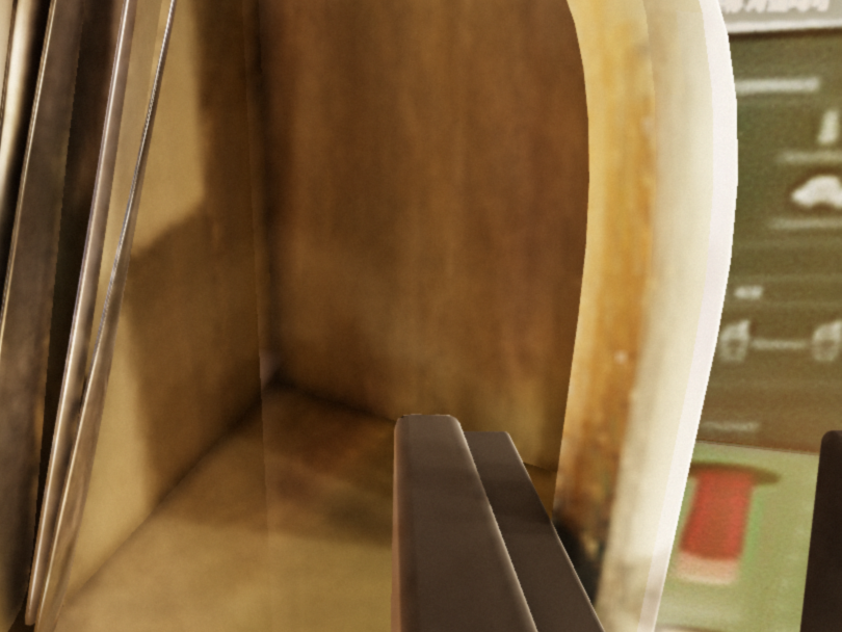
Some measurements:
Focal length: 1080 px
Is the arm lined up on the spot at (x=153, y=390), give or take 5 cm?
Answer:
no
What is the depth gap between the gripper fingertips and the metal utensil at (x=86, y=431), along the approach direction only (cm)?
Answer:
19.6 cm
Left of the end effector or right of it, where's the metal utensil at (x=86, y=431)?
Answer:
left
From the jaws, how far left or right is the spot at (x=235, y=593) (cm)?
Answer:
left: 4.5 cm
